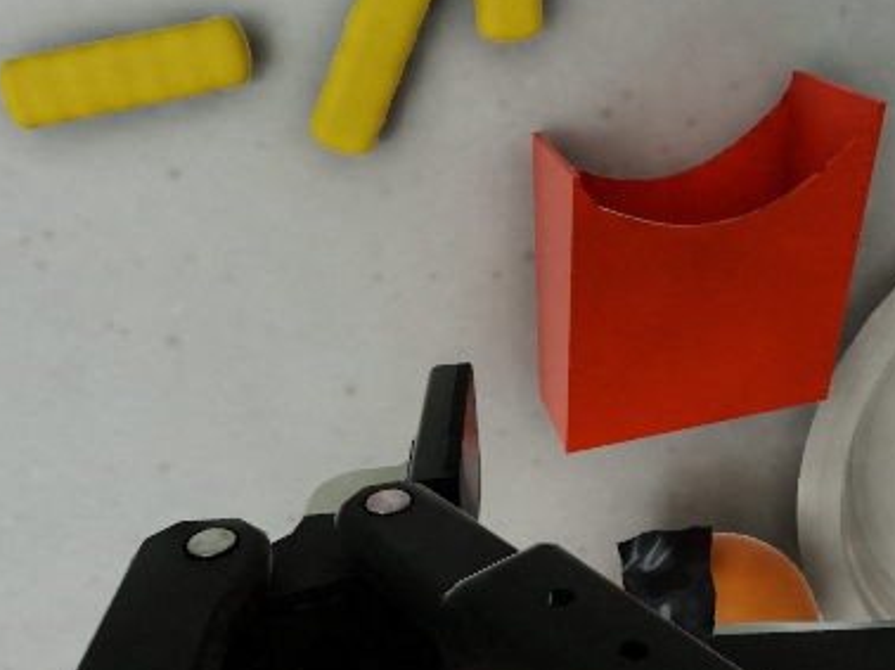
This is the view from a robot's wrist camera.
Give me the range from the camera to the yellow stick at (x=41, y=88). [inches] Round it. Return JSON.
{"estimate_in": 7}
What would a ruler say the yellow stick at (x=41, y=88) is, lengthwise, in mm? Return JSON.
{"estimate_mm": 45}
